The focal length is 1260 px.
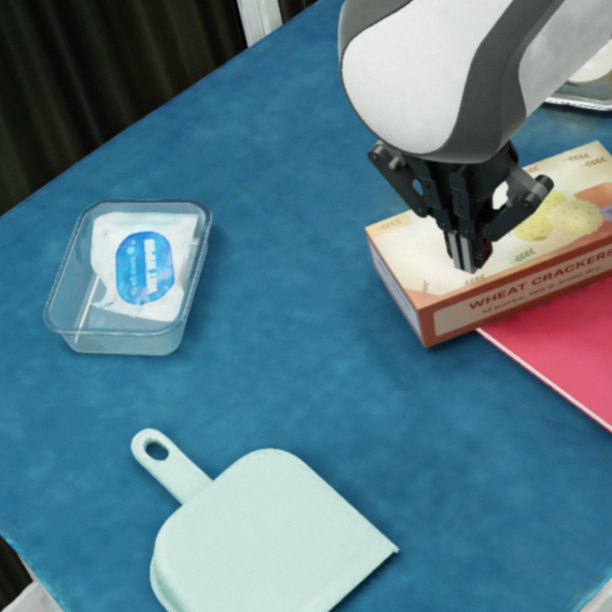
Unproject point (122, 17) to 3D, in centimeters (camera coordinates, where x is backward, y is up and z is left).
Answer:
(-125.3, 29.2, 18.5)

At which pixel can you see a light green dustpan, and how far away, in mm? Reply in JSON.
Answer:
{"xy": [218, 554], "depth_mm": 849}

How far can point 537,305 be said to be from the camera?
95.5cm

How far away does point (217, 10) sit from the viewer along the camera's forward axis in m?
1.35

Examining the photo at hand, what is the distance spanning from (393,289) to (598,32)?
1.285ft

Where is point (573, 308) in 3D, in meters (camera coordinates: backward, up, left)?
(-0.949, -0.001, -0.197)

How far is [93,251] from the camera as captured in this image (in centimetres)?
103.7

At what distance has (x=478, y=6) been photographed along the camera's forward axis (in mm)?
516

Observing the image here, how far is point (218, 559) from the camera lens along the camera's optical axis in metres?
0.85

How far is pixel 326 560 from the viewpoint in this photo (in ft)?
2.75

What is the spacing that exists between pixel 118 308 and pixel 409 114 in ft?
1.57

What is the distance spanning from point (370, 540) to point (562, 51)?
0.39 meters

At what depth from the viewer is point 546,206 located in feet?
3.13

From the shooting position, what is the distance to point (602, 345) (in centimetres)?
92.4

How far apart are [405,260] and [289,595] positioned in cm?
26.0
